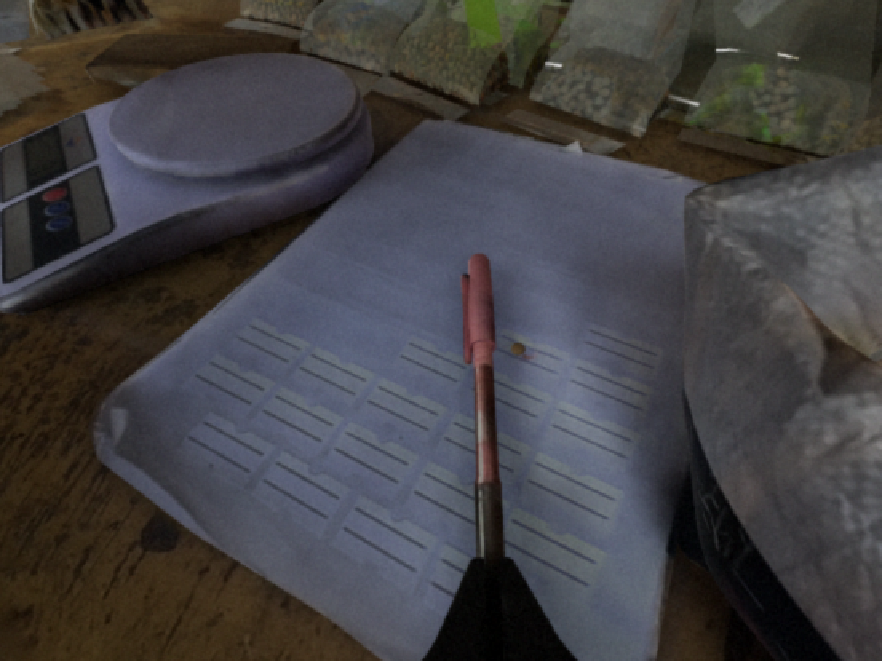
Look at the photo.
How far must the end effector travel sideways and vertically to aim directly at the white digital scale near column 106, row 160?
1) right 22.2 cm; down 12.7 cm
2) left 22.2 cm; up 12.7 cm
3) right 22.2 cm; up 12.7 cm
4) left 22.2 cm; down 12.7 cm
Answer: 2
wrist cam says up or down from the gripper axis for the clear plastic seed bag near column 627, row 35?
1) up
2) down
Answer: 1
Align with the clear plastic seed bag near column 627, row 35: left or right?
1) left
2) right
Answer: 2
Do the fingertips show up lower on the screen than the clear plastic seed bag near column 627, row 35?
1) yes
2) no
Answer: 1
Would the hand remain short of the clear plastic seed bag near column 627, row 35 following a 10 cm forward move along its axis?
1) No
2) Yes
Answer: 2
